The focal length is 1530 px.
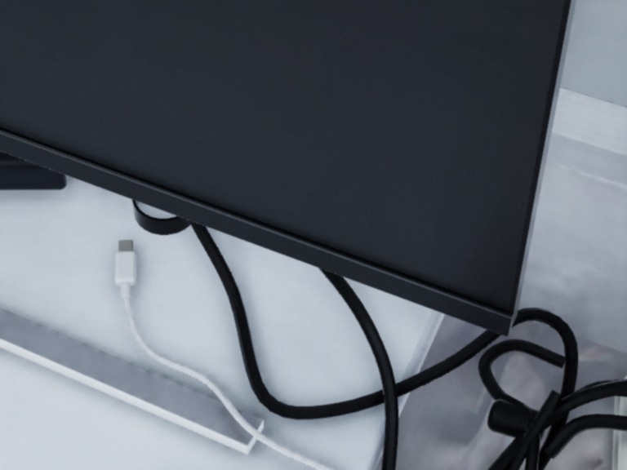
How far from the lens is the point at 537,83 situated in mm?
516

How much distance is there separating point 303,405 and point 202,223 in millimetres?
105

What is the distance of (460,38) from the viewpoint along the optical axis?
516 millimetres

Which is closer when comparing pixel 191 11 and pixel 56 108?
pixel 191 11

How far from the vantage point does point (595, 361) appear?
0.79 meters

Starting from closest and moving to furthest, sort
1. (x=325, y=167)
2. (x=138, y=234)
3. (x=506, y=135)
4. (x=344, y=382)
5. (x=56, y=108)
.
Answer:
(x=506, y=135) < (x=325, y=167) < (x=56, y=108) < (x=344, y=382) < (x=138, y=234)

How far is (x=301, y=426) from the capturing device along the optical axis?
27.35 inches

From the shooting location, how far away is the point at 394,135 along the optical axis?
0.56m

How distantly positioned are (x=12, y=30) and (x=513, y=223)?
0.22 metres

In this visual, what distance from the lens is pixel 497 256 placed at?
0.59m

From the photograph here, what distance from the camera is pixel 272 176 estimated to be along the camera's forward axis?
0.61 m

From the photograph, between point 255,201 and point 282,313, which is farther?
point 282,313

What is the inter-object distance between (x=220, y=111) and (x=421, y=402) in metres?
0.23

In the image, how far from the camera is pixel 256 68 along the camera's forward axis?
0.57 metres

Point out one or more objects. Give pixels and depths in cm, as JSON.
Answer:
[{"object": "white cable", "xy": [125, 264], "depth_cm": 74.0}]

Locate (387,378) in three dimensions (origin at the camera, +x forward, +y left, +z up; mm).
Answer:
(692, -33, -65)

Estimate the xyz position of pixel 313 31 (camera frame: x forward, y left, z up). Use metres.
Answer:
(0.544, 0.000, 0.072)

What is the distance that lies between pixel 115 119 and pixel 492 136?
170mm
